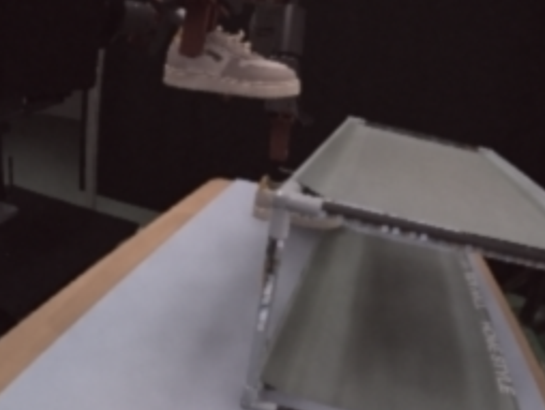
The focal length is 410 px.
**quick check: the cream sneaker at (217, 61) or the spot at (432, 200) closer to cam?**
The spot at (432, 200)

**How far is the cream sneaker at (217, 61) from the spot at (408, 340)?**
37.5 cm

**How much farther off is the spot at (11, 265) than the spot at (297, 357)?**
35.8 cm

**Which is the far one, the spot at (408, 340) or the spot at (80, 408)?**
The spot at (408, 340)

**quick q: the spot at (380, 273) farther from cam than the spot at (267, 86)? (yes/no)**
Yes

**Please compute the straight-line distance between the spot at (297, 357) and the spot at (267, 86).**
27.4 cm

